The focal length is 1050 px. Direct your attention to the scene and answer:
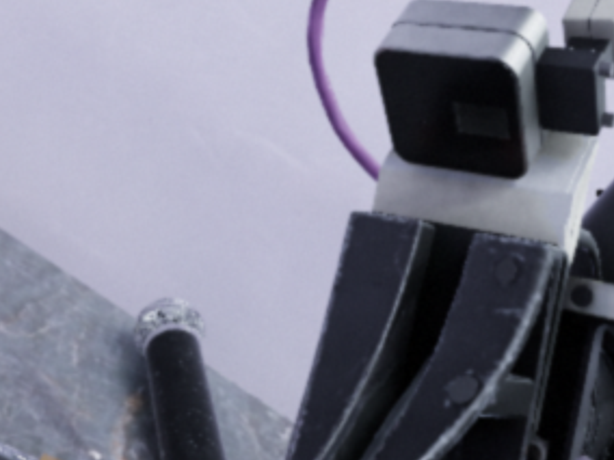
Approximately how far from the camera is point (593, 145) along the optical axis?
11.47 inches

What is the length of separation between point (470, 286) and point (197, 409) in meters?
0.440

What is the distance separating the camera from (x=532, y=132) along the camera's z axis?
11.01 inches

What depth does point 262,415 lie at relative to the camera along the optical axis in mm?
800

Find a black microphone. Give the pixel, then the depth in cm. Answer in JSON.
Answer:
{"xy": [176, 320], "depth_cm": 75.8}

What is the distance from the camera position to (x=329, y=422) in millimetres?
244

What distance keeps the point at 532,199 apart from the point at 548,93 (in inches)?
1.16

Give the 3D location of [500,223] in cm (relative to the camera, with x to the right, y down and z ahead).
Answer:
(5.4, -0.2, 28.8)

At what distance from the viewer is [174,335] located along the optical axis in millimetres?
741

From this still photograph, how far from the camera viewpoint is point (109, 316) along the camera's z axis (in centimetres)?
81.2

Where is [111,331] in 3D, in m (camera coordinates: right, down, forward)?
(-0.145, 0.076, 0.793)

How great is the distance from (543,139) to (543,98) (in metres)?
0.015

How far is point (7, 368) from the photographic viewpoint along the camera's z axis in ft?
2.240

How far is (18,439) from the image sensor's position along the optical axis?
0.625 metres
